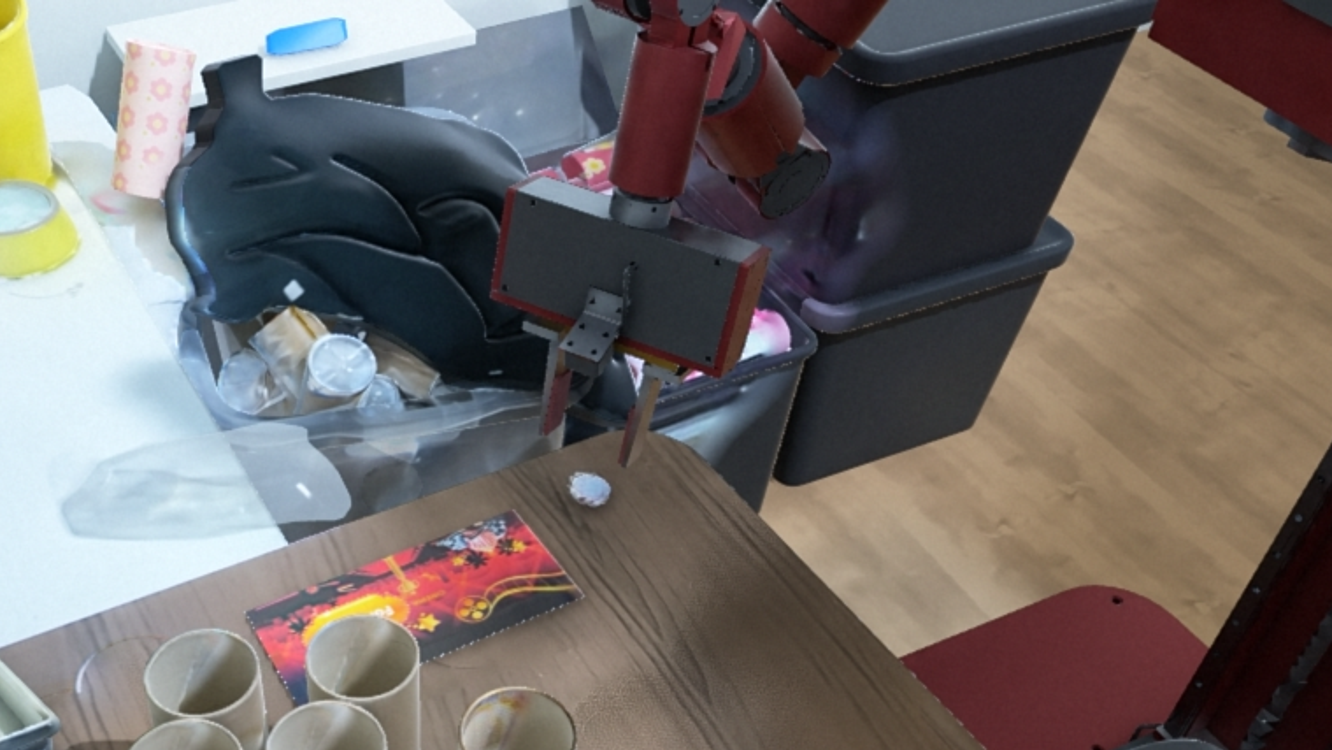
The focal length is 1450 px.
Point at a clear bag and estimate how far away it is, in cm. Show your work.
Location: (192, 473)
Opposite edges: (63, 507), (333, 466)
Span in the image = √((333 − 63)² + (507 − 466)²) = 273 px
True span ≈ 20.0 cm
Distance = focal length × true span ÷ span in the image = 1450 × 20.0 ÷ 273 = 106.2 cm
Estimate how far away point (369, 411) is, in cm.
126.1
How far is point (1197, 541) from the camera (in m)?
2.04
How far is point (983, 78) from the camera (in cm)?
165.2
